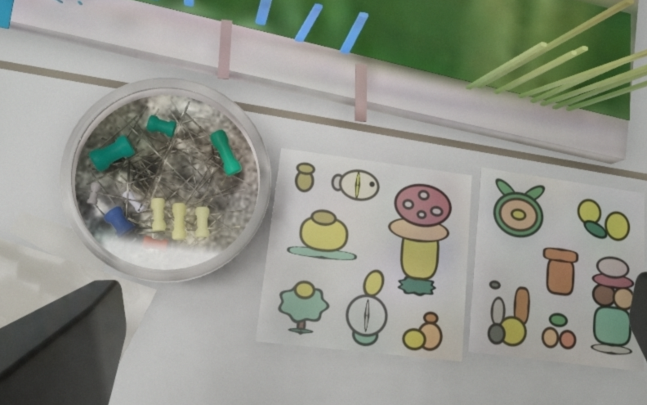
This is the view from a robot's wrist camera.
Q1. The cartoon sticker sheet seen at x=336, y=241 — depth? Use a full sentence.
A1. From the viewpoint of this photo, the cartoon sticker sheet seen at x=336, y=241 is 23 cm away.

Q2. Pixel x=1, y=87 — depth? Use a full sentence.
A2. From the viewpoint of this photo, pixel x=1, y=87 is 22 cm away.

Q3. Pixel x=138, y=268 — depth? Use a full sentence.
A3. From the viewpoint of this photo, pixel x=138, y=268 is 18 cm away.

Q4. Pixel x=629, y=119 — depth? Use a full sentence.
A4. From the viewpoint of this photo, pixel x=629, y=119 is 25 cm away.

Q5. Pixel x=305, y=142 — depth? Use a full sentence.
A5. From the viewpoint of this photo, pixel x=305, y=142 is 23 cm away.

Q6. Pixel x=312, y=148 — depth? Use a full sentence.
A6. From the viewpoint of this photo, pixel x=312, y=148 is 23 cm away.

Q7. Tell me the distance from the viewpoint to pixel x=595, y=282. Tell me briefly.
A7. The photo places pixel x=595, y=282 at a depth of 25 cm.

